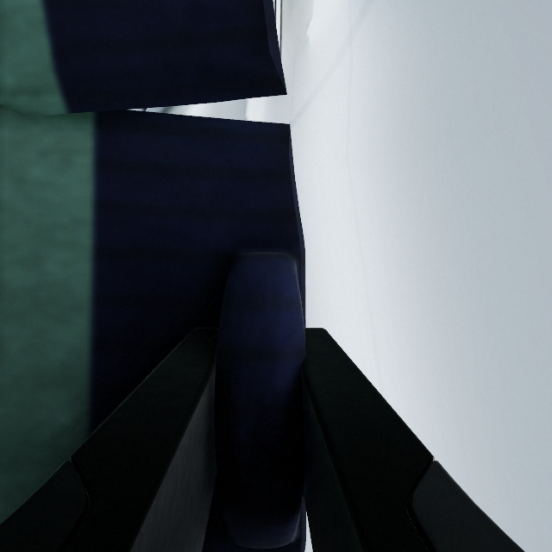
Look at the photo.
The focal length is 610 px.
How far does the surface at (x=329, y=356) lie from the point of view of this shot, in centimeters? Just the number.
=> 8.4
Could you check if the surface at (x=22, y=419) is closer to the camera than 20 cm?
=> Yes.
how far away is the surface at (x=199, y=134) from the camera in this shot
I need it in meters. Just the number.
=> 0.102
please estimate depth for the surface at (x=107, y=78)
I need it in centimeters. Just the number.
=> 9.1
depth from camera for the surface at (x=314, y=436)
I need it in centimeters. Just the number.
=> 7.4
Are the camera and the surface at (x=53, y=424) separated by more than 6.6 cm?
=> Yes.
